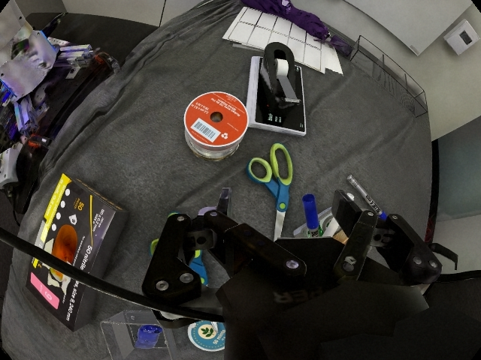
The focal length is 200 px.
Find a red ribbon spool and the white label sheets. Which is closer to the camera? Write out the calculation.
Red ribbon spool: at (200, 112), depth ≈ 29.3 cm
White label sheets: at (248, 30), depth ≈ 44.7 cm
Comparison: 29.3 < 44.7
Closer: red ribbon spool
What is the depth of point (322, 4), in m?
0.479
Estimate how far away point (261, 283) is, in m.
0.070
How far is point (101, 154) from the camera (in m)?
0.318
